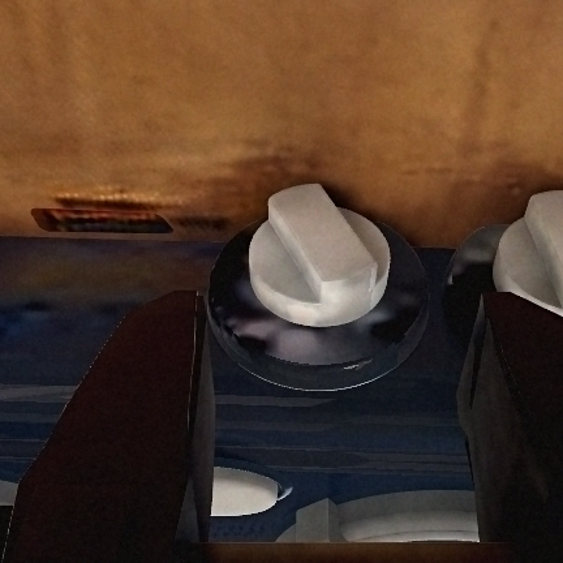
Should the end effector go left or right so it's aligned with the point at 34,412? left
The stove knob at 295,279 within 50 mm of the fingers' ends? Yes
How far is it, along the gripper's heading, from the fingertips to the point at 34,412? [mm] 14
